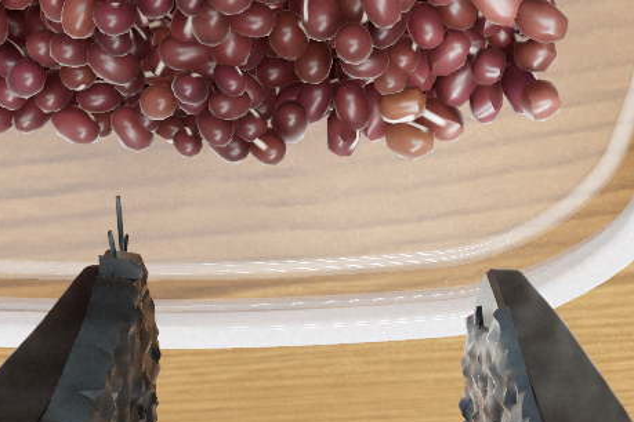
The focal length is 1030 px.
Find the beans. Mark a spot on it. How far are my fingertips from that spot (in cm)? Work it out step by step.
Where the fingertips would meet: pixel (315, 308), depth ~ 11.3 cm
Beans: pixel (267, 146), depth ~ 17.8 cm
Ahead = object depth - fingertip depth = 17.8 - 11.3 = 6.5 cm
Right of the fingertips ~ -1.0 cm
Down from the fingertips ~ -2.4 cm
Straight-line distance = sqrt(ahead**2 + right**2 + down**2) = sqrt(6.5**2 + (-1.0)**2 + (-2.4)**2) = 7.0 cm
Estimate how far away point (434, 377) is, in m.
0.306
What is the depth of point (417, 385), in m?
0.309
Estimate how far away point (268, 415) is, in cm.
32.0
